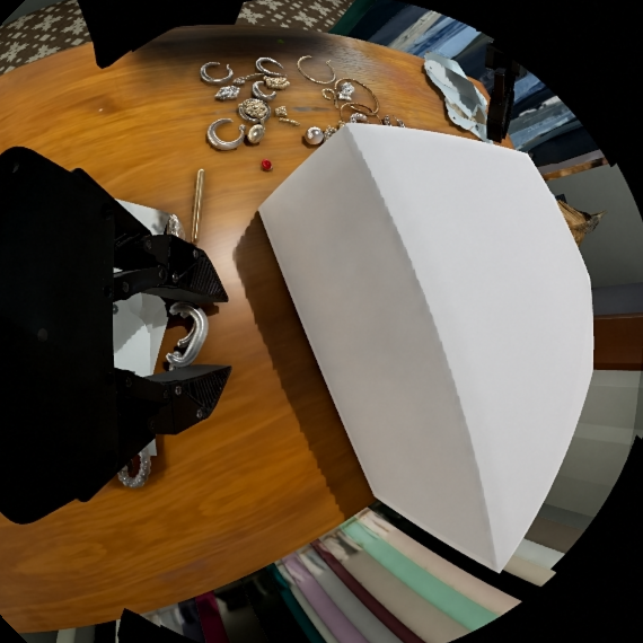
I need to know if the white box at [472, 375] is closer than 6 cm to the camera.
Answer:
nope
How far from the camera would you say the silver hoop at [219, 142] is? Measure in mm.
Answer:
203 mm or so.
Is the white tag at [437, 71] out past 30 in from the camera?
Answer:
nope
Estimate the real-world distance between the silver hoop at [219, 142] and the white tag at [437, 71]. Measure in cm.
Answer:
I'd say 38.3 cm.
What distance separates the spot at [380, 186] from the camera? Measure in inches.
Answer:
Looks like 4.5 in.
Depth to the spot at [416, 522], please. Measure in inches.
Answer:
Close to 8.1 in.
